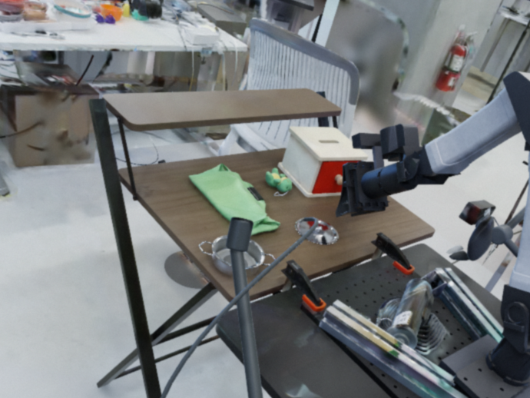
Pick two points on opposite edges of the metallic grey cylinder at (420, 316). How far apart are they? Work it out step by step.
Physical size ≈ 11.3 cm
Edge pixels: (392, 297), (446, 333)
Size in the image = √((446 − 392)² + (333 − 297)²) = 65 px
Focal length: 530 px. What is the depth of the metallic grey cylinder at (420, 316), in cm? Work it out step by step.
Distance from the camera = focal length × physical size / size in the image = 530 × 11.3 / 65 = 92.1 cm
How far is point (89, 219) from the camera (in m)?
2.12
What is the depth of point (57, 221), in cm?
205.6
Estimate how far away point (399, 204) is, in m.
1.35
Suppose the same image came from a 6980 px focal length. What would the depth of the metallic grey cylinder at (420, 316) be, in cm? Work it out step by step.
Distance from the camera = focal length × physical size / size in the image = 6980 × 11.3 / 65 = 1213.4 cm
